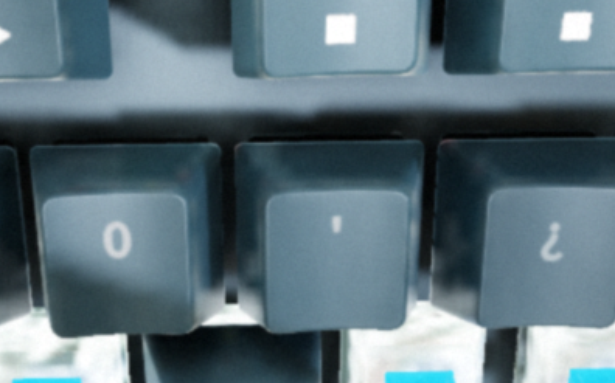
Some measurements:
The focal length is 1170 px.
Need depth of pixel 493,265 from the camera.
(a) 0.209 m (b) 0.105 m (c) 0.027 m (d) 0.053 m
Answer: (b) 0.105 m
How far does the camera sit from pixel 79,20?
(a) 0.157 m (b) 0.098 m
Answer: (b) 0.098 m
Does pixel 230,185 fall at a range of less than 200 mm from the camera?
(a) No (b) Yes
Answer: (b) Yes
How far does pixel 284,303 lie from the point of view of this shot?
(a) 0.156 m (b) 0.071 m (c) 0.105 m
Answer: (c) 0.105 m
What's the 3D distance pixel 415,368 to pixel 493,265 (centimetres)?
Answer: 2.1 cm
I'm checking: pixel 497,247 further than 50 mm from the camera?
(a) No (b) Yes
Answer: (b) Yes
